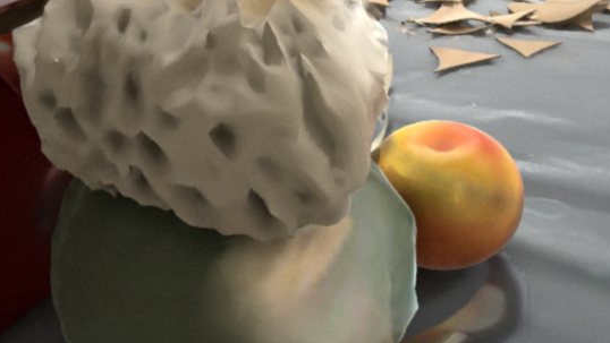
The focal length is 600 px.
Prompt: Pixel (x=263, y=163) vs the tan triangle offcut seen at (x=525, y=48): is the first one farther from the camera?
[a] No
[b] Yes
Response: a

Prompt: Pixel (x=488, y=253) vs pixel (x=129, y=280): is the first one farther from the camera?
[a] No
[b] Yes
Response: b

Prompt: Pixel (x=534, y=29) vs pixel (x=106, y=303): is the first one farther from the camera?
[a] Yes
[b] No
Response: a

Prompt: If I'm looking through this camera, how far away is pixel (x=373, y=169)?
[a] 5.3 in
[b] 9.1 in
Response: b

Prompt: Please tell me the depth of pixel (x=490, y=189) as seen from the camera.
[a] 6.2 in
[b] 4.0 in
[c] 9.5 in
[d] 14.6 in
Response: c

